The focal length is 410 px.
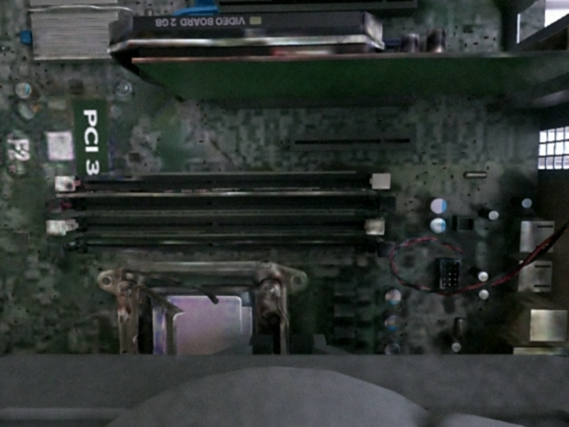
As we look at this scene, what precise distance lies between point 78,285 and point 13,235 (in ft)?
0.132

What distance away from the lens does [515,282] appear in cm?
18.9

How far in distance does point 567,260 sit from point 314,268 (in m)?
0.109

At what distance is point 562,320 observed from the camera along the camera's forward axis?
0.576 feet

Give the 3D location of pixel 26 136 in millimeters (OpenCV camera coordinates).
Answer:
(-127, -38, 203)

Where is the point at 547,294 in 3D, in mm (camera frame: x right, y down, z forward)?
(120, 37, 189)

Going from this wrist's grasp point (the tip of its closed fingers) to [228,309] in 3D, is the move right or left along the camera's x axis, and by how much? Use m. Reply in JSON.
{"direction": "left", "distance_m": 0.026}

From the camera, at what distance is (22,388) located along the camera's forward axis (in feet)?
0.375

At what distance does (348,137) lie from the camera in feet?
0.612

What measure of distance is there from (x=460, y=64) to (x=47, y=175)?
0.190 m

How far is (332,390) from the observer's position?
0.059 m

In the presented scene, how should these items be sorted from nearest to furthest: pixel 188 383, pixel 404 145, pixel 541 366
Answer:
pixel 188 383, pixel 541 366, pixel 404 145

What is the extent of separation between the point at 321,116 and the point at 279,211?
0.162 feet

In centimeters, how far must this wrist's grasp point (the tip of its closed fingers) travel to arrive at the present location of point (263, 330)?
1.8

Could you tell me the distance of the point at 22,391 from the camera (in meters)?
0.112

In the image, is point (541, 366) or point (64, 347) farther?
point (64, 347)

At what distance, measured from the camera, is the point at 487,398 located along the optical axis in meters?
0.109

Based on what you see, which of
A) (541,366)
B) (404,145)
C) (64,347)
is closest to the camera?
(541,366)

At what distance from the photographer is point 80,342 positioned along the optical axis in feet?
0.696

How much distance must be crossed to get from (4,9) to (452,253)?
0.245 m

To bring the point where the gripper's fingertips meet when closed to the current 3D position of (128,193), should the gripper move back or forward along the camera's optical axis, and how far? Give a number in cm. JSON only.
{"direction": "back", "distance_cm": 2.0}

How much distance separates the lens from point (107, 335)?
0.211 metres

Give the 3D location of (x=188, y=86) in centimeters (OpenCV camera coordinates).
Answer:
(-3.7, -4.9, 16.1)

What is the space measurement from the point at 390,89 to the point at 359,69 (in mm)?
36

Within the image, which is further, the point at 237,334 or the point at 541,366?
the point at 237,334

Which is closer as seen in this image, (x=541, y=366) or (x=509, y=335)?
(x=541, y=366)

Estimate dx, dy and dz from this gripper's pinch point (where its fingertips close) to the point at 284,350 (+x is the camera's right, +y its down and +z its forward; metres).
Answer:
(0.001, 0.005, 0.012)
